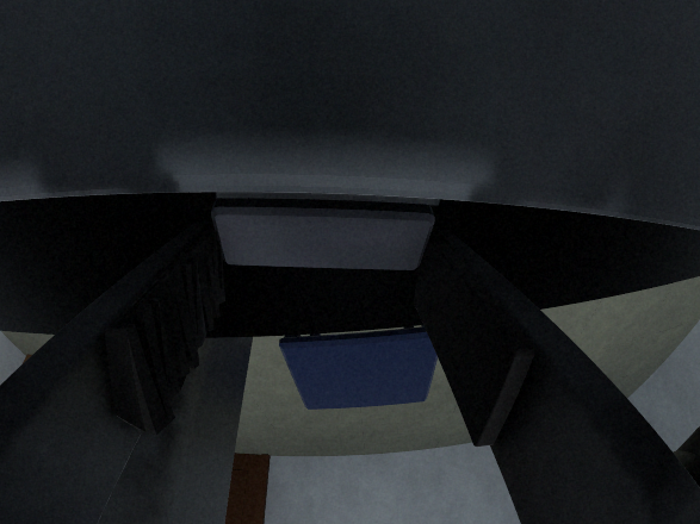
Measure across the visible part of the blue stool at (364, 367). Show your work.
Real size: about 32.2 cm
Edges: (290, 373), (436, 363)
Size in pixels = sqrt((436 - 290)^2 + (373 - 363)^2) = 146 px
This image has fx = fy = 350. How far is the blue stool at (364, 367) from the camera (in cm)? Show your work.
Depth = focal length * real size / size in pixels = 350 * 32.2 / 146 = 77.2 cm
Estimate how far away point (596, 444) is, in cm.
2.2
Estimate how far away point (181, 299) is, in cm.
5.8
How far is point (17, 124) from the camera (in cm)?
4.9
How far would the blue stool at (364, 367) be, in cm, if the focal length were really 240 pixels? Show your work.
Depth = focal length * real size / size in pixels = 240 * 32.2 / 146 = 52.9 cm
